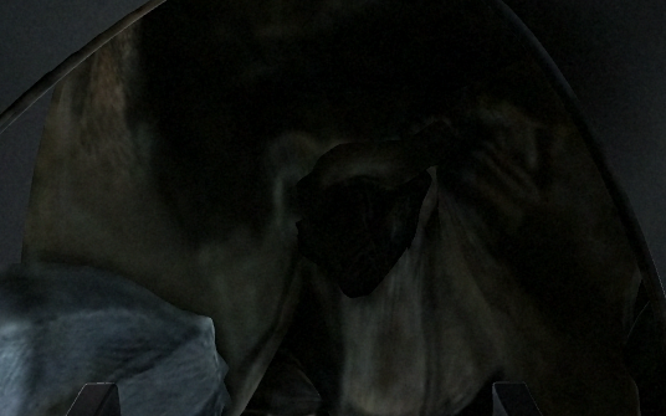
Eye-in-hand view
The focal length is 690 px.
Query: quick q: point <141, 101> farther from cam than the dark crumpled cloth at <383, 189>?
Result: yes
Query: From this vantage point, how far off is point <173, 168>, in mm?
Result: I'd estimate 378 mm.
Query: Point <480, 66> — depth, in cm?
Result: Depth: 36.9 cm.
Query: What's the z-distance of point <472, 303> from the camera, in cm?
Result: It's roughly 38.7 cm from the lens.
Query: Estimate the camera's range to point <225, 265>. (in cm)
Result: It's 34.6 cm away.
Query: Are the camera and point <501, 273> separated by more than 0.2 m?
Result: yes
